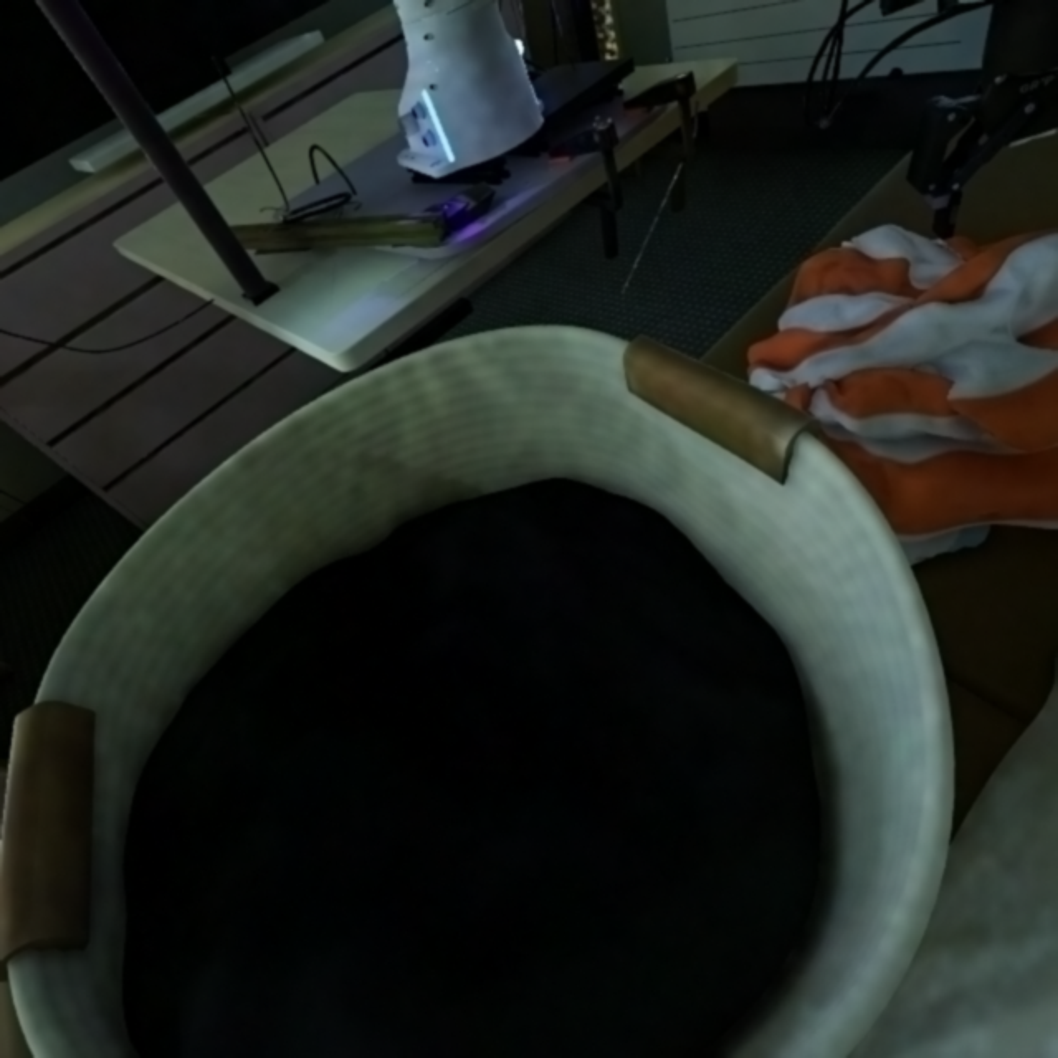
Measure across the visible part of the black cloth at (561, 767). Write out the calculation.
Physical size: about 36.6 cm
Endpoints: (144, 767), (812, 767)
Size in the image = 812 - 144 = 668 px
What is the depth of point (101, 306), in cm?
151.4
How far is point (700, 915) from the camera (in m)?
0.240
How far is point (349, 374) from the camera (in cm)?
203.1
